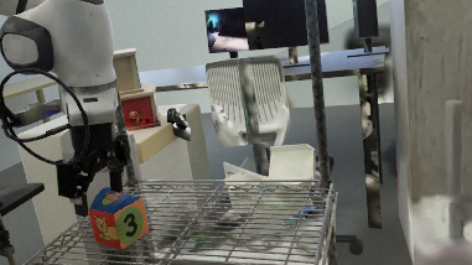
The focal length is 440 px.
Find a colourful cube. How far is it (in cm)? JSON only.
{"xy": [122, 221], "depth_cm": 82.6}
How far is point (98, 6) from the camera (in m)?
0.623
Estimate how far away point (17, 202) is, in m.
1.071
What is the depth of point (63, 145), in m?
1.283
